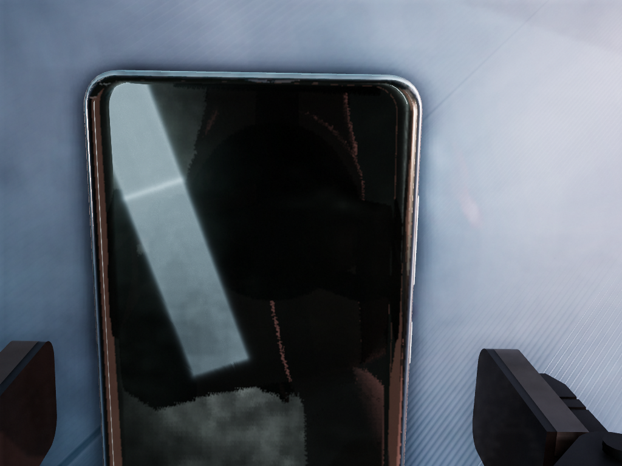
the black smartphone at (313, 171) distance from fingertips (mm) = 46
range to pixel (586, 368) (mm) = 185
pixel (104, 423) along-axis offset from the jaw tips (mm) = 20
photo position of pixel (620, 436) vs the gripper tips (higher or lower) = lower
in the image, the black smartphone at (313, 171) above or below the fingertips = above
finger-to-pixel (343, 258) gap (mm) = 33
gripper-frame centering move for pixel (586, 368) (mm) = 81 to the right, then 12 down
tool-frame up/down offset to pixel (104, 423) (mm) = 20 down
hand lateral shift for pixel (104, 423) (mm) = 40 to the left
